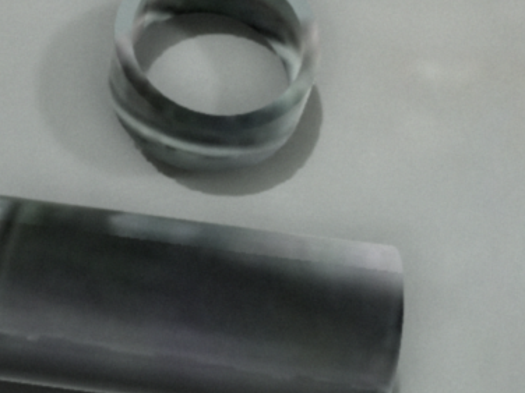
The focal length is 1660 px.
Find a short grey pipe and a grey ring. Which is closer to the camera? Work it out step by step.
Short grey pipe: at (143, 322), depth ≈ 18.8 cm
Grey ring: at (299, 36), depth ≈ 21.6 cm
Depths: 18.8 < 21.6
Closer: short grey pipe
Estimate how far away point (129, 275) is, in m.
0.188
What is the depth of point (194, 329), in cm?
18.8
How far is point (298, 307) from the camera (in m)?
0.188
